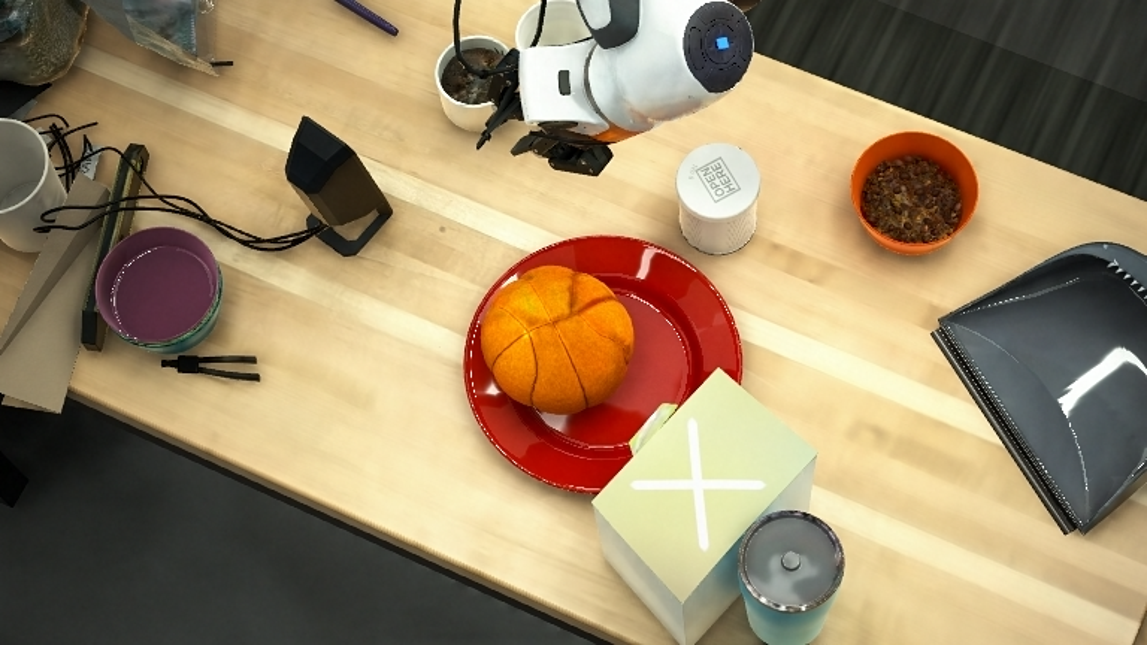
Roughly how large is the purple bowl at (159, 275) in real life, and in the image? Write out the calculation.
Actual size ≈ 11.4 cm
Opposite edges: (95, 285), (217, 285)
Size in pixels = 217 - 95 = 122 px
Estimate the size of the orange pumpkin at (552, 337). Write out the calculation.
Actual size ≈ 13.7 cm
Opposite edges: (486, 312), (627, 366)
Size in pixels = √((627 - 486)² + (366 - 312)²) = 151 px
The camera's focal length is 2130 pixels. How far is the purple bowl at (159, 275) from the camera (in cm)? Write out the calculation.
Distance = focal length × actual size / size in pixels = 2130 × 11.4 / 122 = 199.0 cm
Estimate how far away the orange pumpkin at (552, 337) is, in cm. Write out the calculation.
Distance = focal length × actual size / size in pixels = 2130 × 13.7 / 151 = 193.3 cm
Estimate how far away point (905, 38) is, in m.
3.27
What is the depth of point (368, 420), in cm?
201.1
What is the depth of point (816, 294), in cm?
203.0
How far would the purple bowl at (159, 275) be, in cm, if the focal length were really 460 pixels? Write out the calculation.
Distance = focal length × actual size / size in pixels = 460 × 11.4 / 122 = 43.0 cm
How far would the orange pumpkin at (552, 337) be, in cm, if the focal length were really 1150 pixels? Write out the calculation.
Distance = focal length × actual size / size in pixels = 1150 × 13.7 / 151 = 104.3 cm
